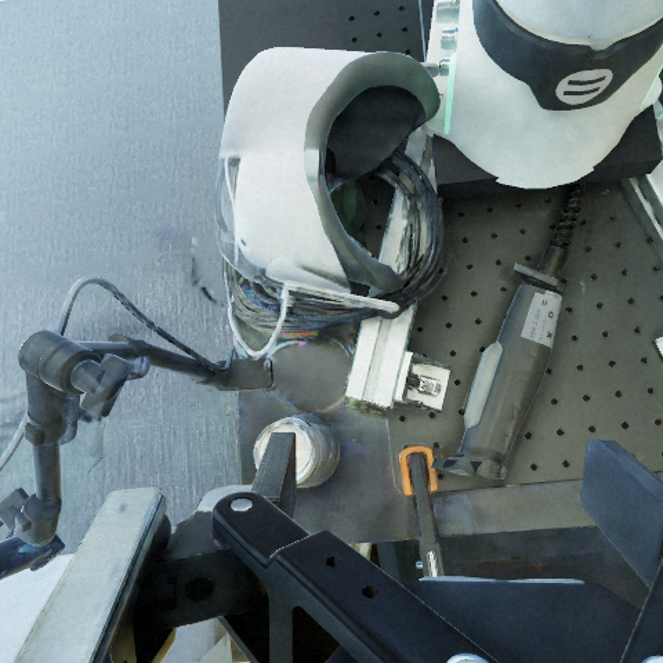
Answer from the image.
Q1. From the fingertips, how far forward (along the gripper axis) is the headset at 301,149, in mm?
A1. 214 mm ahead.

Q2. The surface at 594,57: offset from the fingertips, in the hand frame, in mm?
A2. About 109 mm right, 154 mm up and 157 mm forward.

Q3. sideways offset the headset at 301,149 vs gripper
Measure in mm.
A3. It's 57 mm left.

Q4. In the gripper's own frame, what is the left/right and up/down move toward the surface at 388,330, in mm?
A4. To line the gripper up with the surface at 388,330 in its own frame, it should move 9 mm right and 27 mm down.

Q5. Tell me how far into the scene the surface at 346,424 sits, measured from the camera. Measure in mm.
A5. Roughly 468 mm.

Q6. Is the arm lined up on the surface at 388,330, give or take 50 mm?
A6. yes

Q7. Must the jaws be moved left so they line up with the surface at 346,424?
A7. yes

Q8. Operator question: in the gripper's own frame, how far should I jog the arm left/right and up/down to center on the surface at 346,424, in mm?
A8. To line the gripper up with the surface at 346,424 in its own frame, it should move 27 mm left and 116 mm down.

